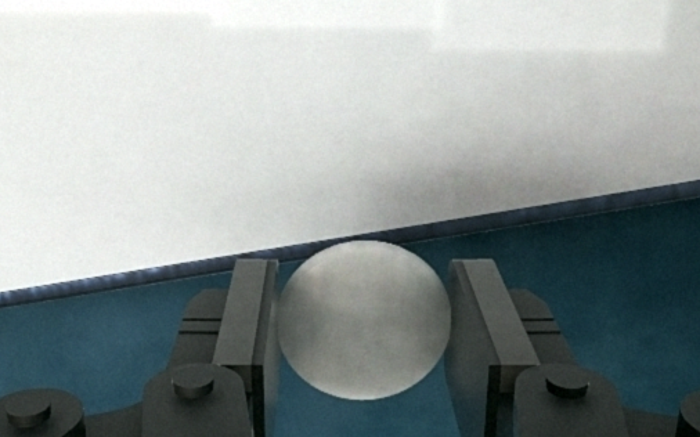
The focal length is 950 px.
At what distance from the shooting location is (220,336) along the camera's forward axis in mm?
128

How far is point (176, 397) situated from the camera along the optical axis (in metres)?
0.112

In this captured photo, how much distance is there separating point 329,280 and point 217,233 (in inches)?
2.32

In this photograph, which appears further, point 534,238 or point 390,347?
point 534,238

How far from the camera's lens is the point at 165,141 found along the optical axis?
195 mm

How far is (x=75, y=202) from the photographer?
200 mm

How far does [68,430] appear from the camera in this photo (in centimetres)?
10.5

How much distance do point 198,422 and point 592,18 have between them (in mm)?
119

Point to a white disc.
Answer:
(363, 351)

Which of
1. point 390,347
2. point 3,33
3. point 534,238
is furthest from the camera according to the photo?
point 534,238

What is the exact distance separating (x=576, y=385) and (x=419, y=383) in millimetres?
111

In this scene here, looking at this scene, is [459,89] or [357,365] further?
[459,89]

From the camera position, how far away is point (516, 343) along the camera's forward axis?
0.418ft

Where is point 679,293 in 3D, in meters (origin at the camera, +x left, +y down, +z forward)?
(-0.073, 0.017, 0.214)

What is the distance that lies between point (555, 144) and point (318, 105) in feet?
0.160

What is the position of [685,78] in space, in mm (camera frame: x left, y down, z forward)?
(-66, -28, 191)

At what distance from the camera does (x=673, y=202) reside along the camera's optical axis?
20.6cm

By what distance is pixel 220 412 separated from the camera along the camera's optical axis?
0.109 meters
